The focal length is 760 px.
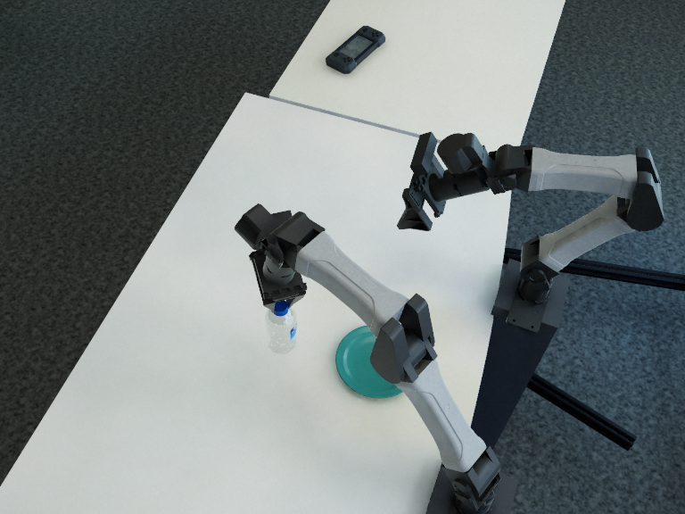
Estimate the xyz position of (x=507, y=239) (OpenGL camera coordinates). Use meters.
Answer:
(0.597, 0.063, -2.762)

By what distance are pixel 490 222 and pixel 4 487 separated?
1175mm

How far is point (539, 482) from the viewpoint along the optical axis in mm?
2212

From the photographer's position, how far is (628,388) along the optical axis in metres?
2.42

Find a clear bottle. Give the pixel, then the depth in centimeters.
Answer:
(286, 335), 147.7 centimeters

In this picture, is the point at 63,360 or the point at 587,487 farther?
the point at 63,360

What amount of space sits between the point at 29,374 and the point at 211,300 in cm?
99.1

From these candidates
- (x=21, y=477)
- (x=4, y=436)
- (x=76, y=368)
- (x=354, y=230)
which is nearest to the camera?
(x=21, y=477)

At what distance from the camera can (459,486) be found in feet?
4.19

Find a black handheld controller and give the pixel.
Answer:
(359, 53)

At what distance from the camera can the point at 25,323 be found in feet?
7.97

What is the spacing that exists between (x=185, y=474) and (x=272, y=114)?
0.99m

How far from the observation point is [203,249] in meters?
1.72

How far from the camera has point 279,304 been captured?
1446 millimetres

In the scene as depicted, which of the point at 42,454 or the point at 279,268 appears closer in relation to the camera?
the point at 279,268

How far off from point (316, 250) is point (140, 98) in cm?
215.3

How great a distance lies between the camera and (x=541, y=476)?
2224 millimetres

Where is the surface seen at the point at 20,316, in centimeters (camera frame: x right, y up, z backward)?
(-103.1, -19.0, -244.3)

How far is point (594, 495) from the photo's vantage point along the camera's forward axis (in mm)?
2198
